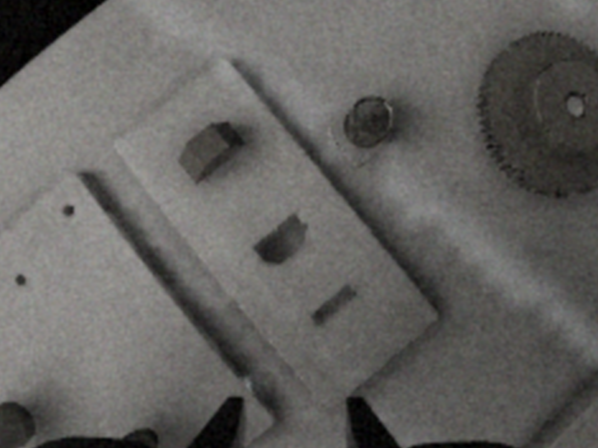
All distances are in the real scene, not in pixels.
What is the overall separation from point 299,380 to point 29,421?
0.097m

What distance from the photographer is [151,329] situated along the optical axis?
0.189 metres

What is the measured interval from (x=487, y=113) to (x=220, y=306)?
0.116 m

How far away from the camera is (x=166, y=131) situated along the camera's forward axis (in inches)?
7.57

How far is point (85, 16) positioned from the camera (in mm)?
208

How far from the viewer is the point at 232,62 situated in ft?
0.665

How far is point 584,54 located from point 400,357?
0.133 meters

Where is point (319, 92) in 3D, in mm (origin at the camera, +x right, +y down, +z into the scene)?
(7, -46, 204)

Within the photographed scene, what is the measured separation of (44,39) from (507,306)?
0.669 ft

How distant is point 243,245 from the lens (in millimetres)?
192

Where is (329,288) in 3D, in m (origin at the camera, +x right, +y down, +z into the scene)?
(0.010, 0.021, 0.192)

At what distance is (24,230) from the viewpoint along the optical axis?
0.188 metres

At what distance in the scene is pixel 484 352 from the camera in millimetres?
202

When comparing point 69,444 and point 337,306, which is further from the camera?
point 337,306

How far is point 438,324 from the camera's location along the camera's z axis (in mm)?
201

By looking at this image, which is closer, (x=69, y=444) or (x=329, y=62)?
(x=69, y=444)
